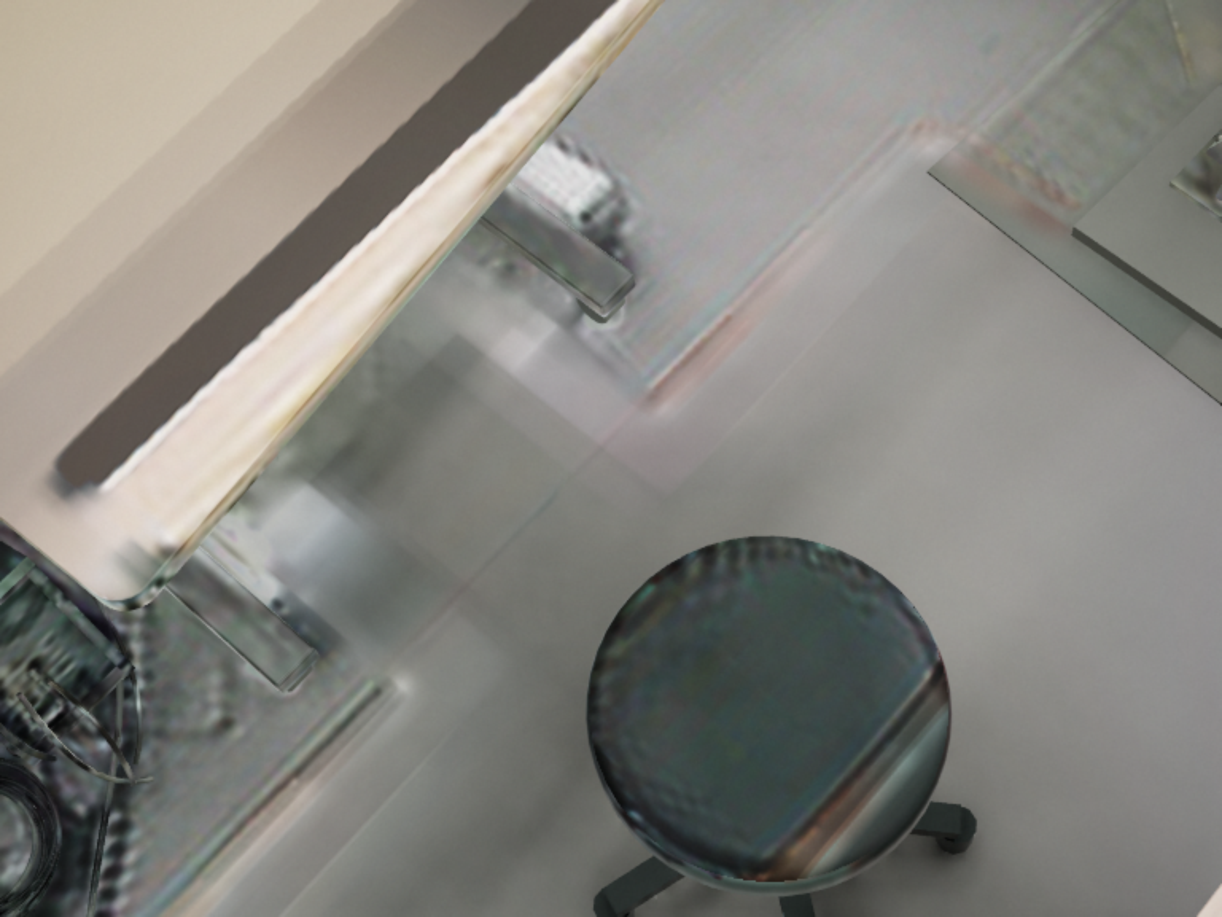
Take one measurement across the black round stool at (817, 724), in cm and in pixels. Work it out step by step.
True size ≈ 31.0 cm
Edges: (587, 734), (951, 719)
Size in the image = √((951 − 587)² + (734 − 719)²) = 364 px
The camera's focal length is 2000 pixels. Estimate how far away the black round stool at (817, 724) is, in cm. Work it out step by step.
Distance = focal length × true size / size in the image = 2000 × 31.0 / 364 = 170.3 cm
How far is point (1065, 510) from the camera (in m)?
2.221
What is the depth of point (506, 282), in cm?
239.6
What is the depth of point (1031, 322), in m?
2.317
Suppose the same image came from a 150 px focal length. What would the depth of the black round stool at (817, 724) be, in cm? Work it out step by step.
Distance = focal length × true size / size in the image = 150 × 31.0 / 364 = 12.8 cm
